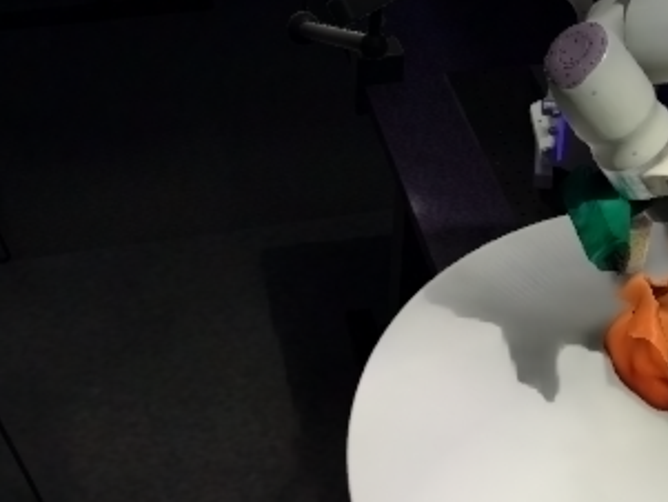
Operator: How much distance separates the camera from pixel x=58, y=429, in metres?
Robot: 3.07
Operator: What distance separates pixel x=72, y=418 from pixel x=424, y=38, in metres?
Robot: 1.19
Operator: Between pixel x=489, y=456 and pixel x=507, y=81, which is at greater depth?
Robot: pixel x=507, y=81
Operator: Of the two, pixel x=424, y=38 and pixel x=243, y=467, which is closest to the camera?
Robot: pixel x=424, y=38
Operator: At what distance from the camera does pixel x=72, y=418 appear, in metres?
Robot: 3.10
Operator: what depth is pixel x=103, y=436 at
In metres, please.
Robot: 3.06
